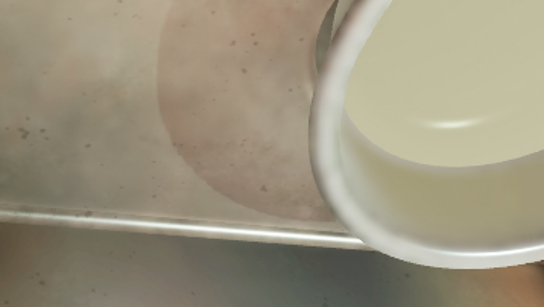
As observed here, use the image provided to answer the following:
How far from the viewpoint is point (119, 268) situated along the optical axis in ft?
1.314

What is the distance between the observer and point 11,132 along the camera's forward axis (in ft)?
1.189

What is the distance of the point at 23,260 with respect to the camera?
380 millimetres

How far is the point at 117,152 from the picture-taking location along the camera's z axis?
0.390 metres

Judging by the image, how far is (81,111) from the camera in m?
0.364

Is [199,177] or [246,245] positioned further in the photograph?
[246,245]

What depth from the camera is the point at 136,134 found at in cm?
38.5

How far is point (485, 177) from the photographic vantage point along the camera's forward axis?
41.0 centimetres

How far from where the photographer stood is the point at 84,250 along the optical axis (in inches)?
15.80

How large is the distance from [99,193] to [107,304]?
0.075 meters

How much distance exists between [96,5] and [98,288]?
17.6cm

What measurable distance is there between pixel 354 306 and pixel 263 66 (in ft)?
0.613

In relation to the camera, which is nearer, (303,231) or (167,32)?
(167,32)

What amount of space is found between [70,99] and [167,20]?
0.249 feet

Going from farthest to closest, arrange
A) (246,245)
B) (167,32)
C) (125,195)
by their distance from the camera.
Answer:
(246,245) → (125,195) → (167,32)

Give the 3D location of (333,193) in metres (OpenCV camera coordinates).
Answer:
(0.030, 0.020, 0.312)

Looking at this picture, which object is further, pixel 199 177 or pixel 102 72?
pixel 199 177

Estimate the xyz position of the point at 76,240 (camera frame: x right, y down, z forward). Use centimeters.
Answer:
(-13.1, 5.9, 40.5)

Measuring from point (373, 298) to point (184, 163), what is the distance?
0.559 feet

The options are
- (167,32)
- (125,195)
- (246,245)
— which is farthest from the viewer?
(246,245)

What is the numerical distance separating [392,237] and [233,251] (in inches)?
5.36

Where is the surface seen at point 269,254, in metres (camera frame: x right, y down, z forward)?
(-0.002, 0.074, 0.454)

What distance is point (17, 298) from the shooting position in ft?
1.180
